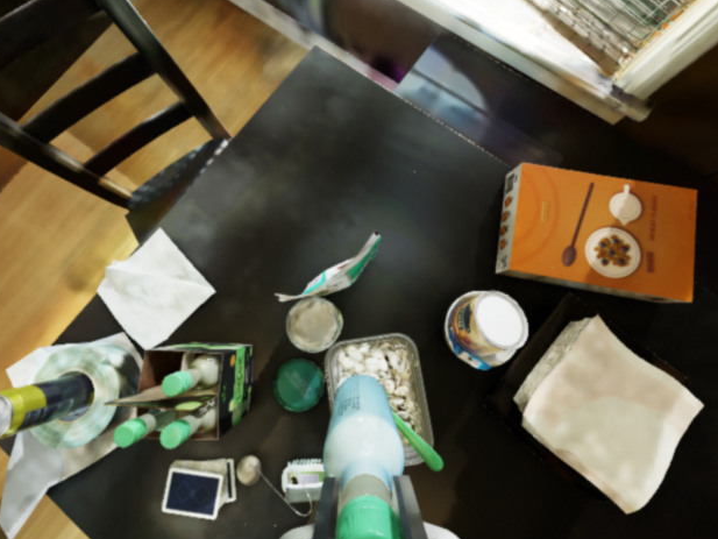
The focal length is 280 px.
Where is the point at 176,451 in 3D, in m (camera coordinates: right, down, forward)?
(-0.309, 0.305, 0.468)

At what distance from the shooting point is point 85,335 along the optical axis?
0.498 m

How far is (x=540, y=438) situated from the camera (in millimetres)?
392

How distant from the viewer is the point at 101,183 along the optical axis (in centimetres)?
75.2

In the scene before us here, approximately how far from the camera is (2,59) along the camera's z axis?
511 mm

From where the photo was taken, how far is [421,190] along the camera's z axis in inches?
20.87

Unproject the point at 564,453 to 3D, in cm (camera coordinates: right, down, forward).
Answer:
(28.4, 25.3, 39.0)

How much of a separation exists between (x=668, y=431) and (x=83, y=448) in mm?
891

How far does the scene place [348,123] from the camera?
553mm

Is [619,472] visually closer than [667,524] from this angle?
Yes

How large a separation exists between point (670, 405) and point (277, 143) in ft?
2.468

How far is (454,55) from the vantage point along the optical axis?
2.918ft

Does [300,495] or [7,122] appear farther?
[7,122]

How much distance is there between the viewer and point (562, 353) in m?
0.418

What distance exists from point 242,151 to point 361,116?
0.247m

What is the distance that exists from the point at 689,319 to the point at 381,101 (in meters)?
0.683

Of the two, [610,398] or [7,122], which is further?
[7,122]
